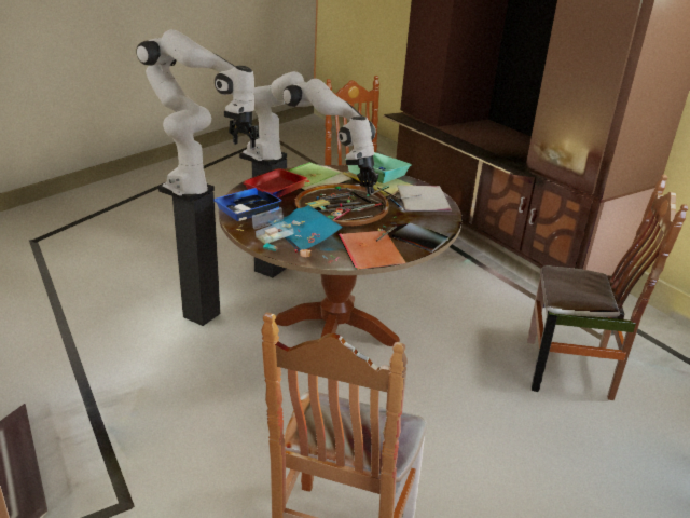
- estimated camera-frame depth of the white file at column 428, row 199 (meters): 3.09
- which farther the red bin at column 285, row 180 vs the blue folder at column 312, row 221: red bin
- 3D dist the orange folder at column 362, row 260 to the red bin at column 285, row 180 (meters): 0.88
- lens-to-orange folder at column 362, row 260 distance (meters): 2.52
